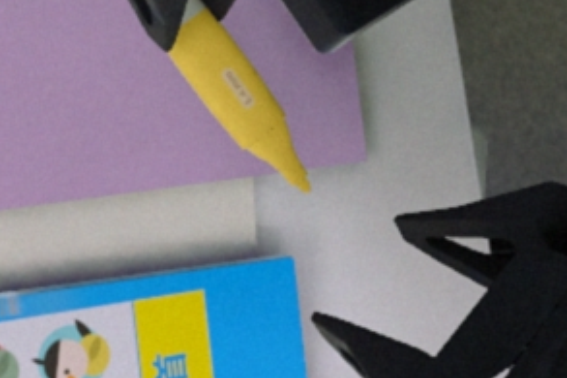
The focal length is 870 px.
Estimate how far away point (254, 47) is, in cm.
47.2
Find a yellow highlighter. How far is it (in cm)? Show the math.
Position in the image: (238, 103)
Edge pixels: (215, 118), (264, 81)
Span in the image = √((264 - 215)² + (118 - 81)²) = 61 px
Real span ≈ 2.7 cm
Distance from the camera = focal length · real span / span in the image = 870 · 2.7 / 61 = 38.5 cm
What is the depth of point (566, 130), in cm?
139.3
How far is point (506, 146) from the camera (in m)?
1.357
